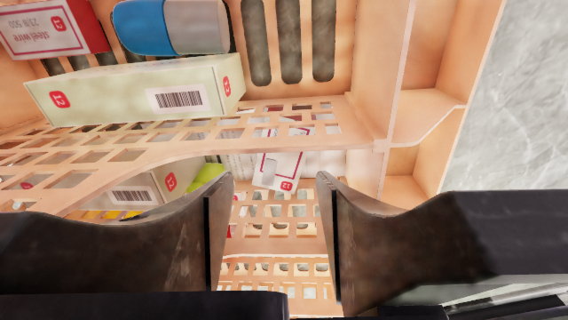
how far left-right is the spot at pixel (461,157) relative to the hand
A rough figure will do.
The left/right gap between the gripper fingers and the spot at pixel (461,157) measures 7 inches to the right.
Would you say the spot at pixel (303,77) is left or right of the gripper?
To reach the spot at pixel (303,77), the hand has to go right.
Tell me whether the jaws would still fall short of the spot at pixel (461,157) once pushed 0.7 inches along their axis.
Yes.
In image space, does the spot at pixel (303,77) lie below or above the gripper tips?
In the photo, the spot at pixel (303,77) is above the gripper tips.
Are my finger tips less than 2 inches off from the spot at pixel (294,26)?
No.
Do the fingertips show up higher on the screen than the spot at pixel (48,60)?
No.
